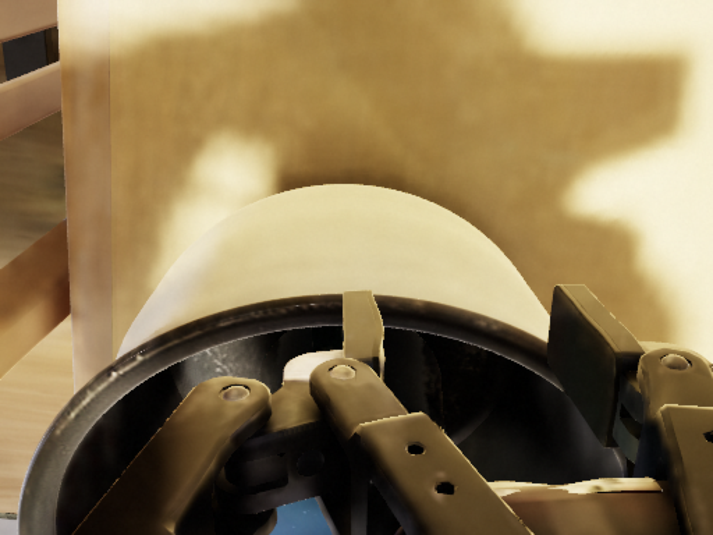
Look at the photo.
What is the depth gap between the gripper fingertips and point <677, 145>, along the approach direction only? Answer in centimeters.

18 cm.

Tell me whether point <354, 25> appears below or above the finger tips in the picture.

Above.

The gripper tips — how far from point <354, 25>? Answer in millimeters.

186 mm.

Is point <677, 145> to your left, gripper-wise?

No.

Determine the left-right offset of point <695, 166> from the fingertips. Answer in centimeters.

15 cm right.

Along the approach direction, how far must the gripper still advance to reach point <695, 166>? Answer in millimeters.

178 mm.

